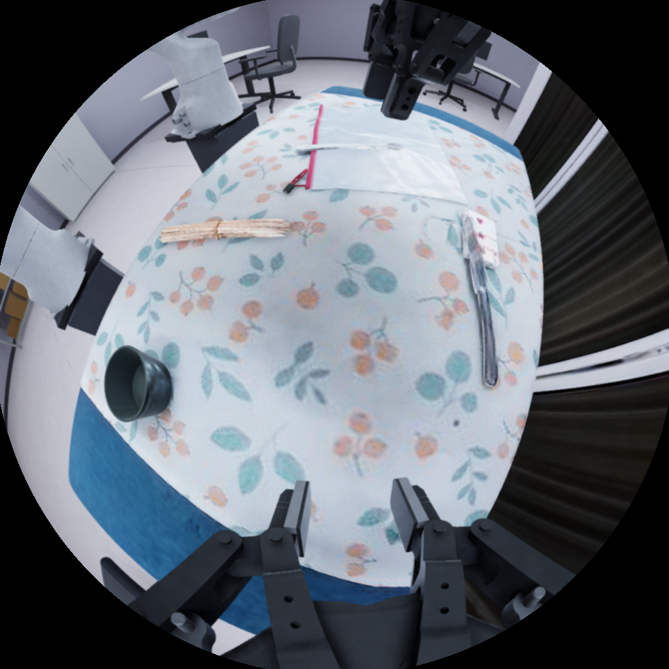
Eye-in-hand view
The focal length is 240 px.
Need depth of the long-handled spoon at <370, 146> from the camera. Tell me briefly.
Looks like 29.4 cm.
Quick one: depth of the knife at <492, 371>? Tell me briefly.
20.3 cm from the camera.
What's farther from the viewpoint: the zip bag at <399, 167> or the dark cup at <137, 398>? Tell me briefly.
My answer is the zip bag.
Work out whether the point at <528, 170> or the point at <462, 398> is the more distant one. Tell me briefly.
the point at <528, 170>
From the viewpoint of this shot, is the point at <402, 514> under 3.7 cm away? Yes or no?
no
Would you say the point at <407, 548> is behind the point at <387, 491>, depth-wise, from the camera's view? Yes or no?
no
Range to the point at <291, 401>? Tell me briefly.
About 21.1 cm.
How much distance separates the camera from the point at <255, 394>? Tell me briefly.
Close to 21.2 cm.
